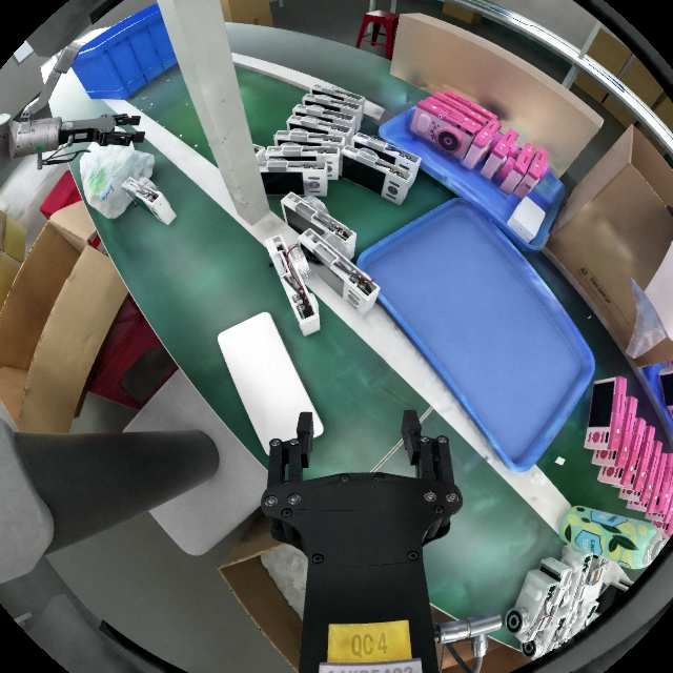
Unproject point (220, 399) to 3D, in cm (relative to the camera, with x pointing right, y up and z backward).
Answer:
(-14.7, -7.9, -34.9)

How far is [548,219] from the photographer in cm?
42.2

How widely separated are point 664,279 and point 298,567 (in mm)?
1144

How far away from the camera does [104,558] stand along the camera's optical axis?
0.839 metres

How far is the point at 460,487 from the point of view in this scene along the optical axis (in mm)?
327

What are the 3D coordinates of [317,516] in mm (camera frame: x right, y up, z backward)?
(-8, -75, -107)

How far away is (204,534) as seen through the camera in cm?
69.7

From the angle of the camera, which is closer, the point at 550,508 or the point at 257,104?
the point at 550,508

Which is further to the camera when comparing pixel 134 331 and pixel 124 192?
pixel 134 331

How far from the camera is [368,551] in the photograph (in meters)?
0.091

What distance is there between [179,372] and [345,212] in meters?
0.703

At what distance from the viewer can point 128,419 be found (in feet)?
3.371

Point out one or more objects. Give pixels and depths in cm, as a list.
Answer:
- green drink bottle (587, 528): 24.4 cm
- blue tray (457, 308): 38.8 cm

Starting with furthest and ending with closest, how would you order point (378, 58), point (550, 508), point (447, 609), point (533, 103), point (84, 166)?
point (378, 58)
point (84, 166)
point (533, 103)
point (550, 508)
point (447, 609)

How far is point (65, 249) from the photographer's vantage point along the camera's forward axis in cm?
62.8

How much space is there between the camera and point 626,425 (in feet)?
0.960

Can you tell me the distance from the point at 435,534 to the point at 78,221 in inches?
36.25

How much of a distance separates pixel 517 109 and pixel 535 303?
1.388ft
